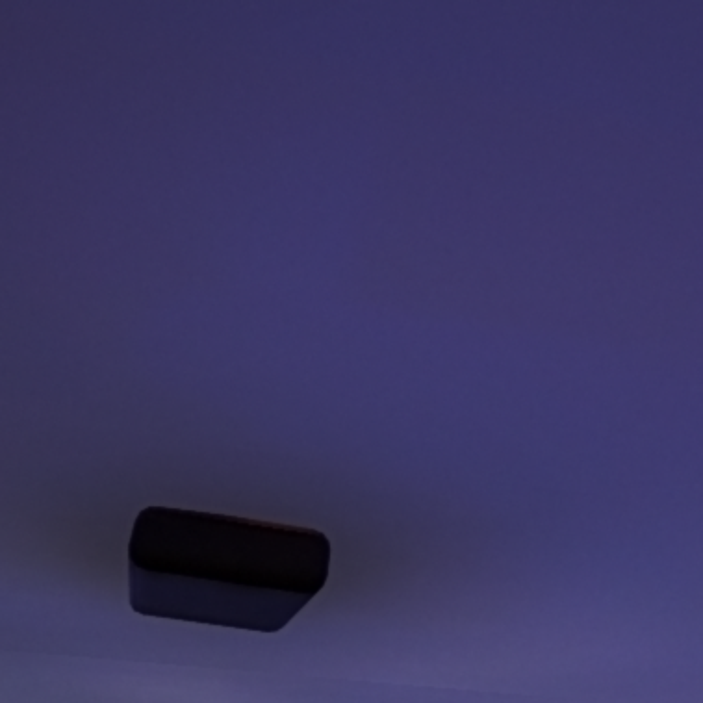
Q: Find the depth of the spot at pixel [145, 598].
A: It's roughly 0.337 meters from the lens.
Q: Estimate the distance that separates the spot at pixel [132, 574] and the spot at pixel [173, 561].
A: 0.026 meters or so.
Q: Which has the lower depth value, the spot at pixel [173, 561] or the spot at pixel [184, 605]?
A: The spot at pixel [173, 561] is in front.
Q: Distance of the spot at pixel [230, 555] relative to the spot at pixel [310, 588]?
A: approx 0.025 meters
Q: How far off is the spot at pixel [238, 605] from whoever took this picture?
A: Around 0.328 meters.
Q: How far off is the spot at pixel [310, 588] from whoever took this picture?
A: That's 0.292 meters.
